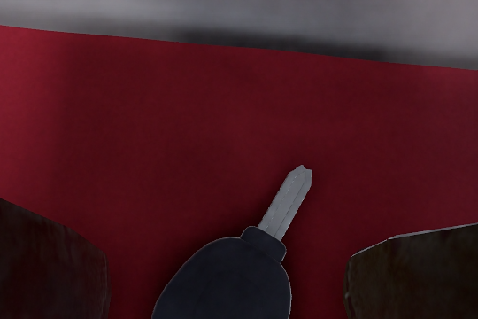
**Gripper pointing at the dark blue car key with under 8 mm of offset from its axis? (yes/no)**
no

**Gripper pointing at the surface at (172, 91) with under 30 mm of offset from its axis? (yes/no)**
yes

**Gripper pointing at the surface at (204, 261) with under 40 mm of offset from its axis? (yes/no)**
yes

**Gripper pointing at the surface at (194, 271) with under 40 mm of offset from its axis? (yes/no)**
yes

